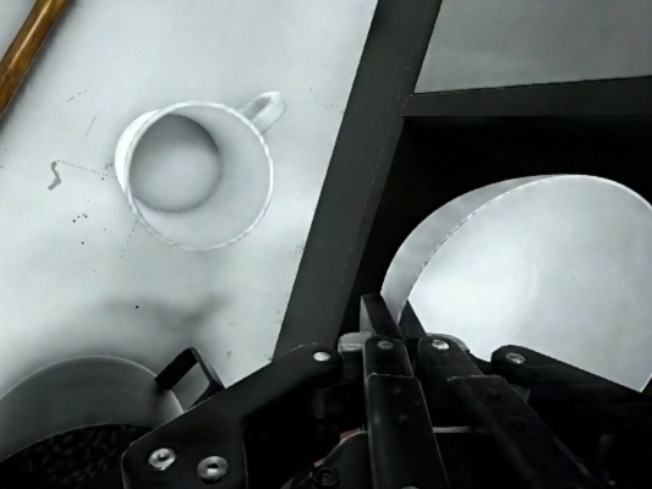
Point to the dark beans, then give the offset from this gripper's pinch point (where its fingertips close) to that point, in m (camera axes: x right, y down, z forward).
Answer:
(100,462), offset (-0.168, 0.114, 0.116)

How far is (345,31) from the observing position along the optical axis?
30.8 centimetres

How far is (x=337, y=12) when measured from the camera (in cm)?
30.2

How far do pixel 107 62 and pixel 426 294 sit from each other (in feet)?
0.691

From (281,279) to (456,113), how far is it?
17.4 cm

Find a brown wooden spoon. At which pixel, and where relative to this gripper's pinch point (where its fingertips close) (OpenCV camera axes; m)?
(27, 49), offset (-0.168, -0.125, 0.044)

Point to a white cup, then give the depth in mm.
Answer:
(182,158), 271 mm

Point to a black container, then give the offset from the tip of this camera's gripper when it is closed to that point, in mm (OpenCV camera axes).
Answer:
(33, 400), offset (-168, 50, 49)

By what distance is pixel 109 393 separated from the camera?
0.743 ft

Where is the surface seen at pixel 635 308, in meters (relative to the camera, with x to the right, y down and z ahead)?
(0.125, 0.026, 0.187)

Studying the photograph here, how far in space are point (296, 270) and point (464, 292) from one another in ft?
0.508

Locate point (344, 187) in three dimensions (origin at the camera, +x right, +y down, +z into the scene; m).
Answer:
(0.012, -0.038, 0.304)

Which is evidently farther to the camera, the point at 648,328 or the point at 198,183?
the point at 198,183

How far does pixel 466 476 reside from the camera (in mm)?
82

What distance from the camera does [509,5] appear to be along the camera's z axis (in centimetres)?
20.3

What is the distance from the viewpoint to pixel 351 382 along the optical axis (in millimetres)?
116

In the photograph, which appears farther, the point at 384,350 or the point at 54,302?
the point at 54,302

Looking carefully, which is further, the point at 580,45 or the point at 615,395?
the point at 580,45

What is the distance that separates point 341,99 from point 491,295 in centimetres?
18.0

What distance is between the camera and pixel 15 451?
0.606 feet

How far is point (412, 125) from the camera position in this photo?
0.850 ft
